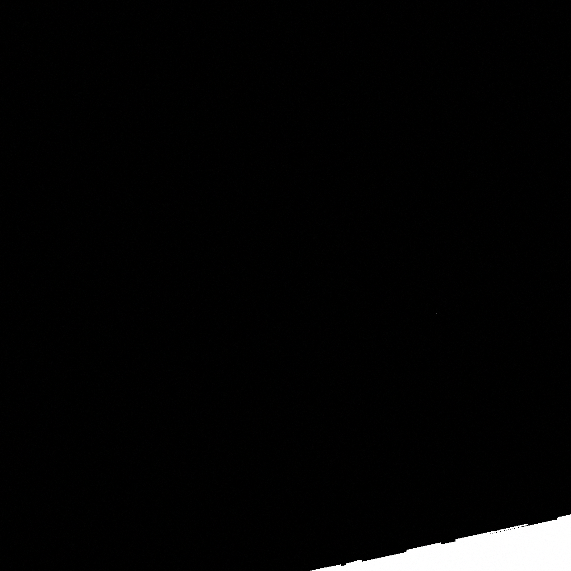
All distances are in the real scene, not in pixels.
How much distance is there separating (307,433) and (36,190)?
2.882 feet

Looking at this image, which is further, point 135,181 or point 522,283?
point 522,283

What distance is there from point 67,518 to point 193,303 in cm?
54.9

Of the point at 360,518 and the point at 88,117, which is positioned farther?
the point at 360,518

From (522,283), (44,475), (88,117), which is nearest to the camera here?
(88,117)

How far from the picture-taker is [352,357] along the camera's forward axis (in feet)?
12.484

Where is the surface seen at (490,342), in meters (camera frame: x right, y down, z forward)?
(0.468, 0.131, 3.929)

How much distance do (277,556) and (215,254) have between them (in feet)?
2.582

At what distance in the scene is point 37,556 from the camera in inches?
145.82

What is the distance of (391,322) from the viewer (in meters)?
3.807

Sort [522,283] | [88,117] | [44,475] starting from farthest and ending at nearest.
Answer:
[522,283]
[44,475]
[88,117]

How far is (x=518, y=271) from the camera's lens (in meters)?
3.881

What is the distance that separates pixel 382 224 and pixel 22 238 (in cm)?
79.1

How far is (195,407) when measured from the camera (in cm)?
370.6

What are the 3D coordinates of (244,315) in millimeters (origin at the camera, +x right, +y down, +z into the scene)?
(-87, 63, 3662)

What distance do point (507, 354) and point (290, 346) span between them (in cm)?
55.3

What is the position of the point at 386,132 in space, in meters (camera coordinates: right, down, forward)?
(0.213, -0.323, 3.618)

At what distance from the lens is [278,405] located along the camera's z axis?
3.782 metres

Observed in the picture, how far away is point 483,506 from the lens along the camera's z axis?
161.79 inches

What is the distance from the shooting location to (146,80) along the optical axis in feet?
11.076

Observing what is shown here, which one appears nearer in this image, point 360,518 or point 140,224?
point 140,224

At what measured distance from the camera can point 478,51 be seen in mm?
3626

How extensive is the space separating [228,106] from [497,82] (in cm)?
61.0
